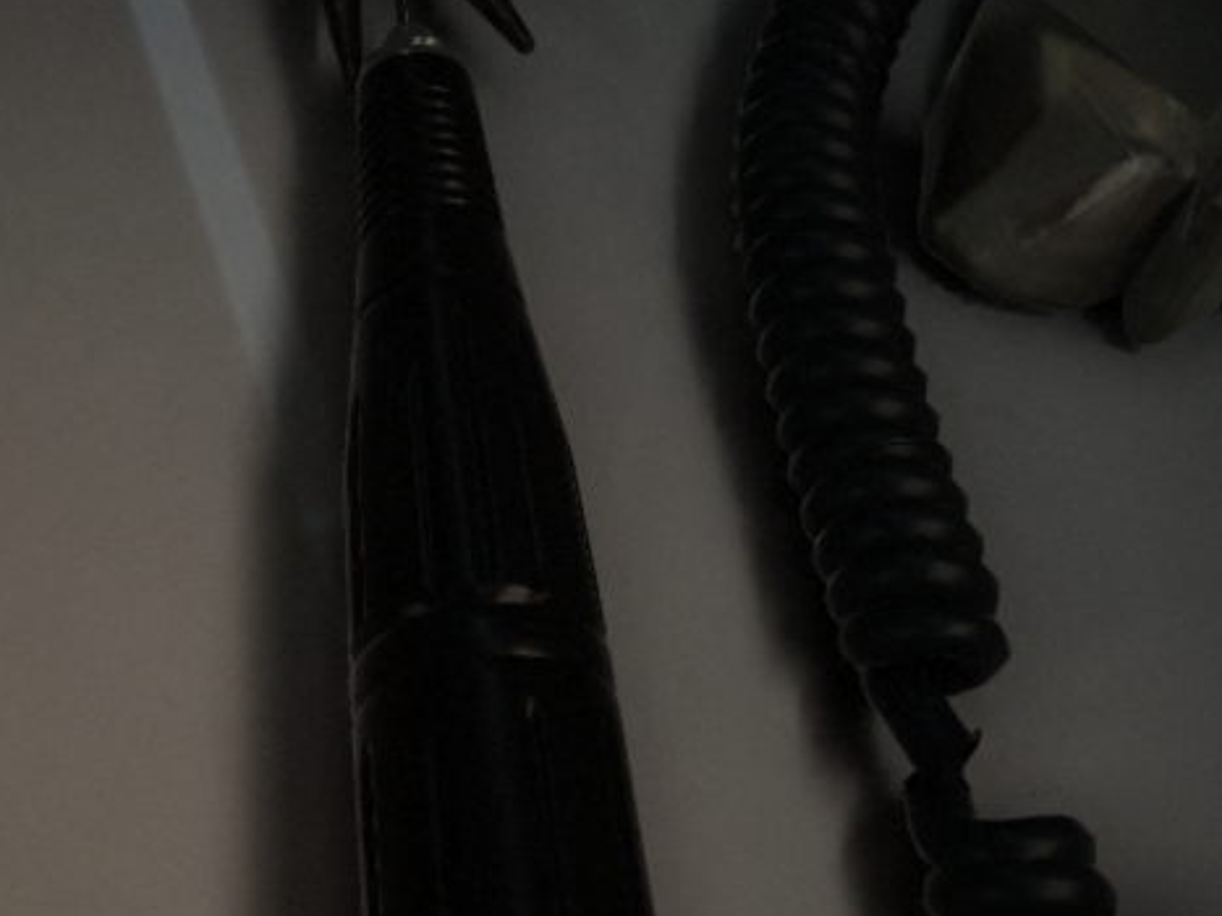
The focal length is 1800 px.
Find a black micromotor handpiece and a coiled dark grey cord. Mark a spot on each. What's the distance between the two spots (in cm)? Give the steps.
Black micromotor handpiece: at (453, 734), depth ≈ 14.0 cm
Coiled dark grey cord: at (828, 291), depth ≈ 17.4 cm
Gap across the image ≈ 5.3 cm
Depth gap = 17.4 - 14.0 = 3.4 cm
Total distance = √(gap across the image² + depth gap²) = √(5.3² + 3.4²) = 6.3 cm
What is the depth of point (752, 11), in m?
0.213
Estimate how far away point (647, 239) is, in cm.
19.5
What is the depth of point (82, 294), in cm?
18.9
